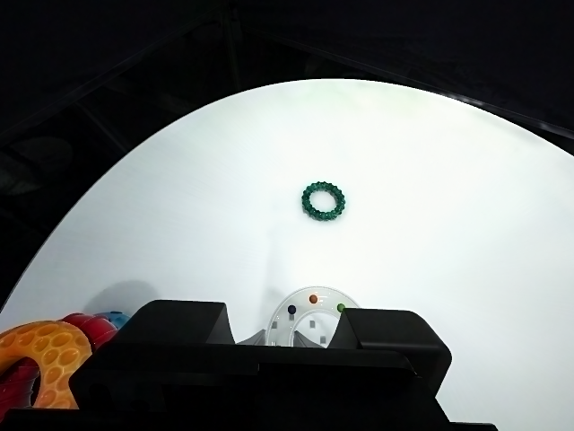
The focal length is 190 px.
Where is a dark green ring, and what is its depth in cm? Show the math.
Location: (309, 190)
Edges: (303, 194), (345, 206)
Span in the image = √((345 - 303)² + (206 - 194)²) = 44 px
Actual span ≈ 6.2 cm
Depth = focal length × actual span / span in the image = 190 × 6.2 / 44 = 26.8 cm
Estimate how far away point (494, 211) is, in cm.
28.6
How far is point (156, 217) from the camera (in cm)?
25.8
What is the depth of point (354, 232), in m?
0.26
